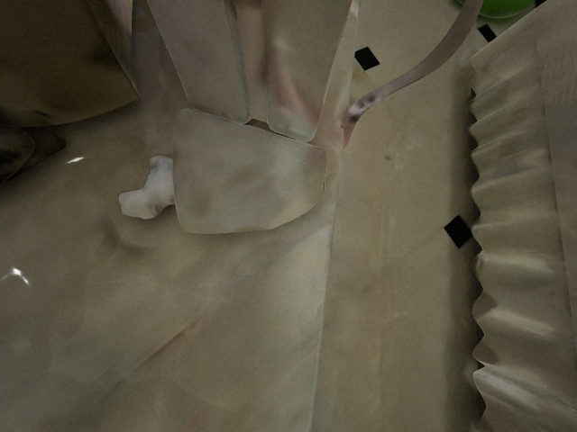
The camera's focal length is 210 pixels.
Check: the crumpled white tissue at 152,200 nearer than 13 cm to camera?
No
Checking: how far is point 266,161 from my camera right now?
Point 266,161 lies at roughly 18.7 cm from the camera.
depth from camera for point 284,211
From where the picture was taken, point 284,211 is about 19.3 cm away.
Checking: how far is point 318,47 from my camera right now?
Point 318,47 is at a depth of 14.4 cm.
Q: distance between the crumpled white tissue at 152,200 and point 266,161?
The 3D distance between the crumpled white tissue at 152,200 and point 266,161 comes to 11.2 cm.
